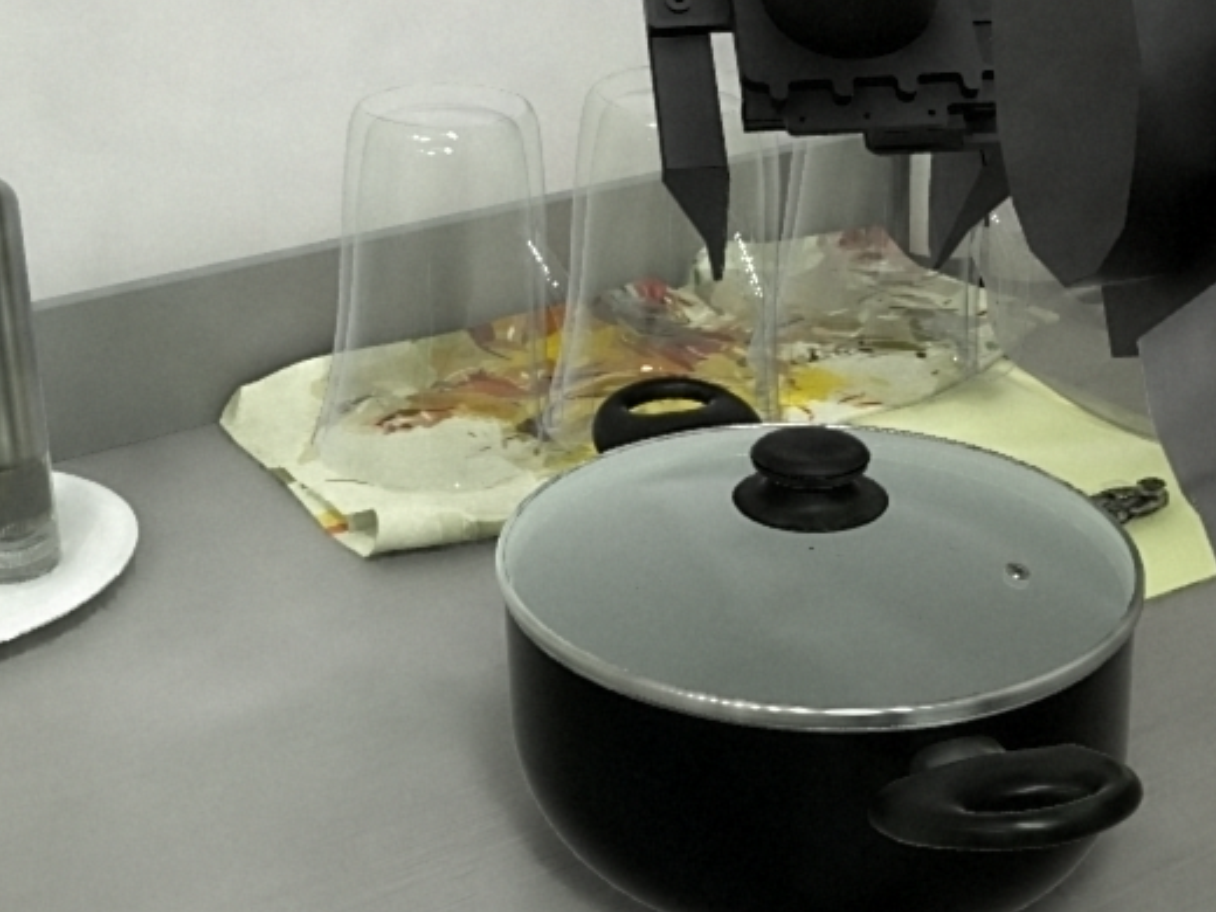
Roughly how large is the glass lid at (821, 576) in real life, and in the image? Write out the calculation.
Physical size ≈ 24.1 cm
Edges: (496, 576), (1145, 576)
Apparent size = 1145 - 496 = 649 px
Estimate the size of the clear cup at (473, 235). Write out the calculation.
Physical size ≈ 22.8 cm
Edges: (445, 490), (490, 86)
Apparent size = √((490 - 445)² + (490 - 86)²) = 406 px
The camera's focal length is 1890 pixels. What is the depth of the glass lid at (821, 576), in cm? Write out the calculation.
Distance = focal length × physical size / apparent size = 1890 × 24.1 / 649 = 70.2 cm
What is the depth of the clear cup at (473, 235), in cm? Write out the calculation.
Distance = focal length × physical size / apparent size = 1890 × 22.8 / 406 = 106.1 cm
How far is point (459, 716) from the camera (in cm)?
84.0
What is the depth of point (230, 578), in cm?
98.1
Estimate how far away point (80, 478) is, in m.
1.074
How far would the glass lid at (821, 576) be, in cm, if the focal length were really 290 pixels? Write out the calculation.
Distance = focal length × physical size / apparent size = 290 × 24.1 / 649 = 10.8 cm
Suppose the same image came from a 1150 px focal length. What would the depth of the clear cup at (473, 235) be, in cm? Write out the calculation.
Distance = focal length × physical size / apparent size = 1150 × 22.8 / 406 = 64.6 cm
